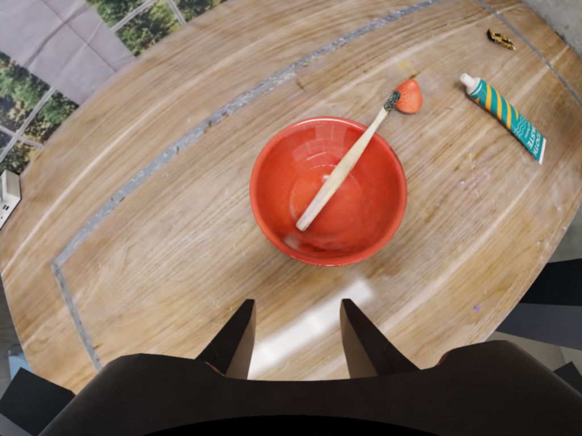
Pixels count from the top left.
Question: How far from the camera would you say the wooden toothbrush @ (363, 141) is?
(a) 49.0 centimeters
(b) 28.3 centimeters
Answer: b

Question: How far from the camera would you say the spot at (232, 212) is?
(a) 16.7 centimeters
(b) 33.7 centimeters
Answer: b

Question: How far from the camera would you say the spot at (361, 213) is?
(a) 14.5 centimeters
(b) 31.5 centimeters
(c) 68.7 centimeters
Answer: b

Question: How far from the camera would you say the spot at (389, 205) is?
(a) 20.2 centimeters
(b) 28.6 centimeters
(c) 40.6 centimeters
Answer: b

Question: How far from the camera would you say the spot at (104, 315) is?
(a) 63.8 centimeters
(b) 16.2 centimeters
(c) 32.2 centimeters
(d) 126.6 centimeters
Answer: c

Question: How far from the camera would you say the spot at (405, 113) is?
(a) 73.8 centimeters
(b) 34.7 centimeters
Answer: b

